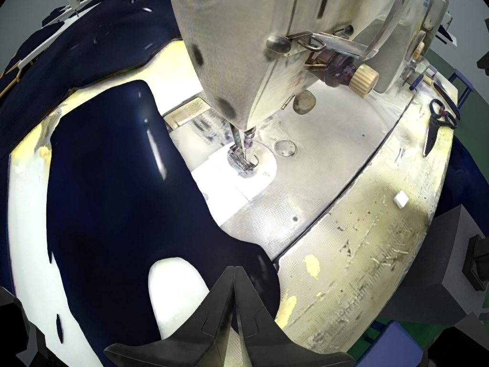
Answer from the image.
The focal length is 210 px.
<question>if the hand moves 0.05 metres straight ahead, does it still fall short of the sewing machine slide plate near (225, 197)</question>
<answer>Yes.</answer>
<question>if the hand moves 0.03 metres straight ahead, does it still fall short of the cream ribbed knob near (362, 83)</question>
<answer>No.</answer>
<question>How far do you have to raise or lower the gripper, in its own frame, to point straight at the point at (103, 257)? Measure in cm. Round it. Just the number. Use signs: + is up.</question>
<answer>-3</answer>
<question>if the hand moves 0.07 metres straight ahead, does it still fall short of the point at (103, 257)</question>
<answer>No.</answer>
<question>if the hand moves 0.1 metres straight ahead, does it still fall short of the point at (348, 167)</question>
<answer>Yes.</answer>
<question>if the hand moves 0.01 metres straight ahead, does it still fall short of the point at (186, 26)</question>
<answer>Yes.</answer>
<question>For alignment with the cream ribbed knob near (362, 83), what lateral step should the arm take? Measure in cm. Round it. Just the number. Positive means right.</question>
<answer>7</answer>
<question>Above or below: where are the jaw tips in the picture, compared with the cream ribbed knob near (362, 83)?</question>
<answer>Below.</answer>
